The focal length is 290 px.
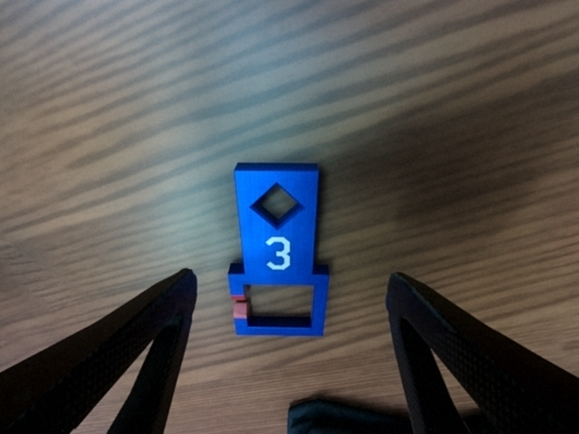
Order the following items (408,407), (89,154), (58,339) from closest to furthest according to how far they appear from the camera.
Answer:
(408,407), (89,154), (58,339)

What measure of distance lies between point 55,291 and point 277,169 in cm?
12.5

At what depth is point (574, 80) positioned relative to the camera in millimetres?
87

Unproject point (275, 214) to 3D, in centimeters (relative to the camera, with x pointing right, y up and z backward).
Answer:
(-0.5, 0.1, -11.3)

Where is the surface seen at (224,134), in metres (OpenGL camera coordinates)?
(-0.022, 0.027, -0.097)

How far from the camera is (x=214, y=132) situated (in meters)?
0.097

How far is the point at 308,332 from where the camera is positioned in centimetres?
14.0

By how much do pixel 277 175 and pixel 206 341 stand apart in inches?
4.27

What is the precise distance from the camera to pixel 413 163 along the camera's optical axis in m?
0.101

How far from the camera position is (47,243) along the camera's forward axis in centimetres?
12.3

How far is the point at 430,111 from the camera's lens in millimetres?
92

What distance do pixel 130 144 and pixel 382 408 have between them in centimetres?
21.2

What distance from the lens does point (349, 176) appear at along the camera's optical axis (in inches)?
4.11

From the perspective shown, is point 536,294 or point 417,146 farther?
point 536,294

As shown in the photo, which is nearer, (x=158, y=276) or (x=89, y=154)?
(x=89, y=154)

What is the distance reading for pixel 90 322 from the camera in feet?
0.491

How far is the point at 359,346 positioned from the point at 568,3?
154mm
